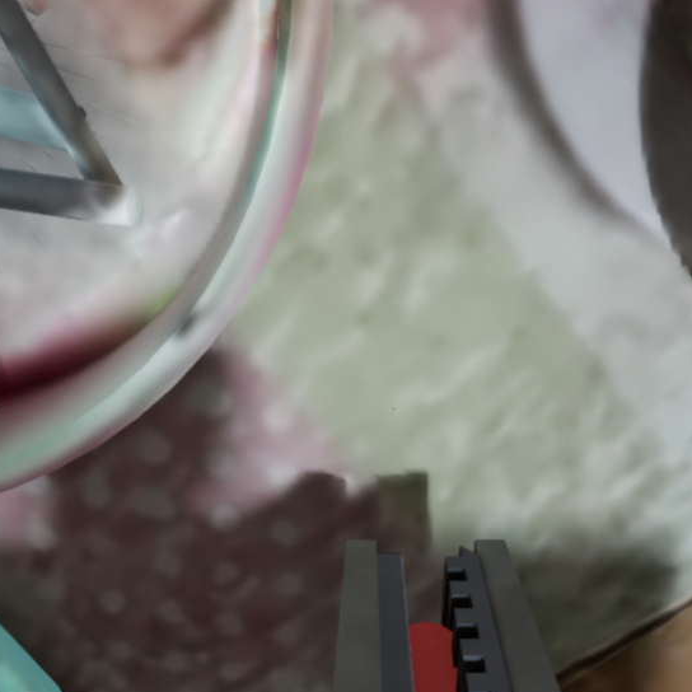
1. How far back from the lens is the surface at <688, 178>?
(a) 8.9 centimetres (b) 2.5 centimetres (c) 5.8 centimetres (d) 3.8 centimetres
(a)
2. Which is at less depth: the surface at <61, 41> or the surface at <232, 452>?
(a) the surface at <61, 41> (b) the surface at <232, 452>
(a)
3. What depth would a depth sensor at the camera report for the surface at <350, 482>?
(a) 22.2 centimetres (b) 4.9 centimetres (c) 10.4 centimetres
(c)
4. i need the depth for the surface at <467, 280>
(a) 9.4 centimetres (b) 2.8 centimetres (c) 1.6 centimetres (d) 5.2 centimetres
(a)
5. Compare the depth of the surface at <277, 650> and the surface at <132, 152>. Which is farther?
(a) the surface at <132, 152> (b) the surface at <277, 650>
(b)
